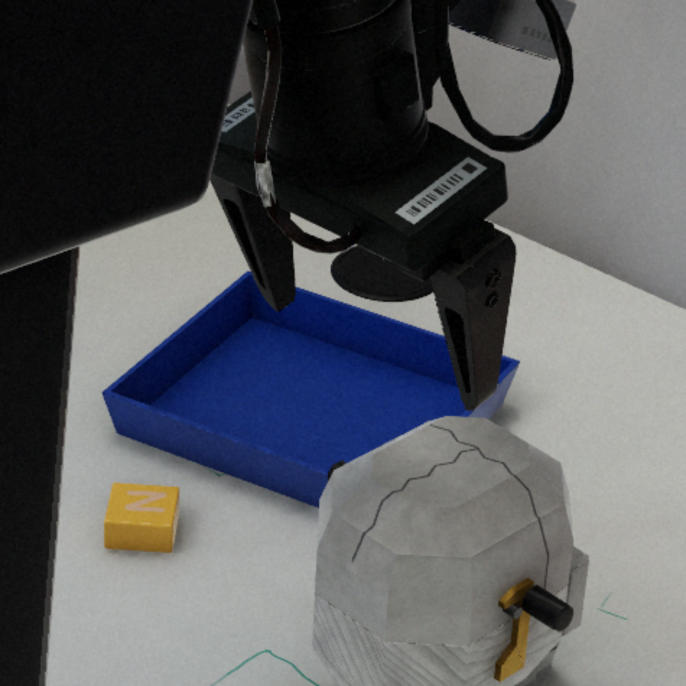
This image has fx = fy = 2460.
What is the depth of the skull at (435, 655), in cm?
101.0
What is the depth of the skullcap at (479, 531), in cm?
94.2
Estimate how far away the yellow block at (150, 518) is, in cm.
105.9
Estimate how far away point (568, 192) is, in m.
1.33
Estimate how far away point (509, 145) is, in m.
0.81
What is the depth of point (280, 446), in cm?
112.7
